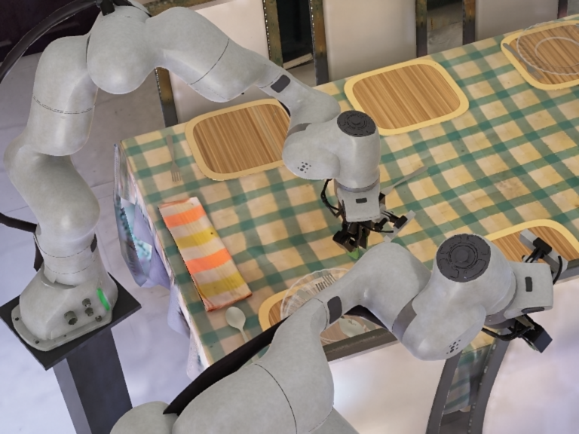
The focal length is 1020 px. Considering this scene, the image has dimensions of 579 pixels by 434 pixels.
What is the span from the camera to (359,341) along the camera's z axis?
5.690ft

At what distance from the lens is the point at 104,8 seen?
1752 millimetres

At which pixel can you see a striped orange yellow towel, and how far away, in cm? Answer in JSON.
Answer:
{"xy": [218, 267], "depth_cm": 222.3}

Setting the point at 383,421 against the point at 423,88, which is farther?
the point at 423,88

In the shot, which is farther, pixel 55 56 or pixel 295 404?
pixel 55 56

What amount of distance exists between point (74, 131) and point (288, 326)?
70.1 cm

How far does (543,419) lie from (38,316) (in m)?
1.154

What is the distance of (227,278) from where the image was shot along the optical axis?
220.1cm

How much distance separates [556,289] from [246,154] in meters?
0.898

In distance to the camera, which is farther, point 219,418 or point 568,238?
point 568,238

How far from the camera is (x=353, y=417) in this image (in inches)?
77.29

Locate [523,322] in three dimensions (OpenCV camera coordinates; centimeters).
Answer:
(32.8, 14.8, 143.5)

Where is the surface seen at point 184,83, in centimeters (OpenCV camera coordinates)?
(-26.5, -33.7, 258.0)

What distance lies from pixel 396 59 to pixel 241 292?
3.077ft

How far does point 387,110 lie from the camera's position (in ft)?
8.429

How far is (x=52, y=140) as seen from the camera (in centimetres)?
181.0

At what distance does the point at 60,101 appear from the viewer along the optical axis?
176.5 centimetres

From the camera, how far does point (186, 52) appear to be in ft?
5.657
